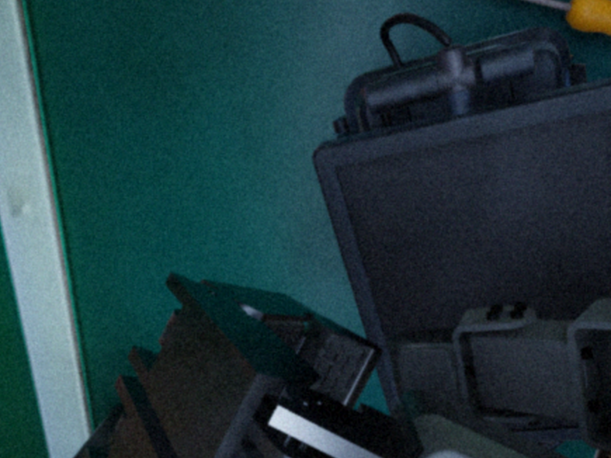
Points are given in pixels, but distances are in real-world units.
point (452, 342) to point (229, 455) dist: 9.1 cm.
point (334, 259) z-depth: 37.6 cm.
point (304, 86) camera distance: 34.1 cm.
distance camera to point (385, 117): 22.8 cm.
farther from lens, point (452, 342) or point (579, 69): Point (579, 69).
